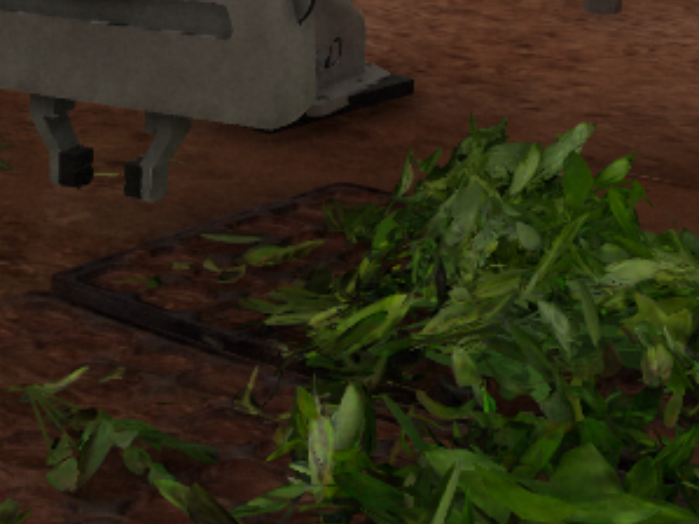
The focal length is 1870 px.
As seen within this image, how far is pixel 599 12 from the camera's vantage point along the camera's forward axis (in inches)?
78.84

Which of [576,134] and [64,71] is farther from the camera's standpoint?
[576,134]

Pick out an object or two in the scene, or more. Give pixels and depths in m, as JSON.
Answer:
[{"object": "green plant cutting", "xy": [312, 307], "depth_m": 0.982}, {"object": "green leafy cutting", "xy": [559, 331], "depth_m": 0.863}]

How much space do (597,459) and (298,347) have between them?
30.7cm

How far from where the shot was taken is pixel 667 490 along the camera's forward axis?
73.0cm

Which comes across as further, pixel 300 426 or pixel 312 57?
pixel 312 57

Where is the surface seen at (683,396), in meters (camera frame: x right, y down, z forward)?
(0.159, 0.064, 0.906)

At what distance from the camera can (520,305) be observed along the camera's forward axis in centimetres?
89.7

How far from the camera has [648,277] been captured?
2.905ft

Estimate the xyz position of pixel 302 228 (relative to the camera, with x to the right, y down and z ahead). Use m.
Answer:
(-0.028, -0.021, 1.137)

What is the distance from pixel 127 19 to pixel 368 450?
249mm

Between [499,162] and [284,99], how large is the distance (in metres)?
0.177

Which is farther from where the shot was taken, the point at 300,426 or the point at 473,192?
the point at 473,192

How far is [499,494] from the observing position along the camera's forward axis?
2.135ft

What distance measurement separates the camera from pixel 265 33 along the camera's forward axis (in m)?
0.830

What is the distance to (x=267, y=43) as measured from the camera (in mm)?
831

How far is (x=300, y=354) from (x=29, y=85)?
0.192 m

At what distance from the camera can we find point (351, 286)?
99.3 centimetres
